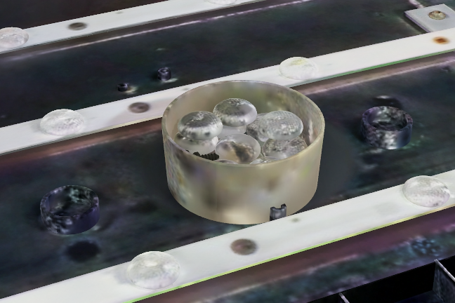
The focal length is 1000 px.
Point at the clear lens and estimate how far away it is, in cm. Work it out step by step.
Location: (286, 120)
Opposite edges: (258, 125), (303, 125)
Size in the image = 303 - 258 = 45 px
Physical size ≈ 1.6 cm
Depth = focal length · physical size / size in the image = 1000 · 1.6 / 45 = 35.6 cm
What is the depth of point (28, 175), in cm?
34.5
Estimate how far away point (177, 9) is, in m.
0.45
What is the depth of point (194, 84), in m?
0.39
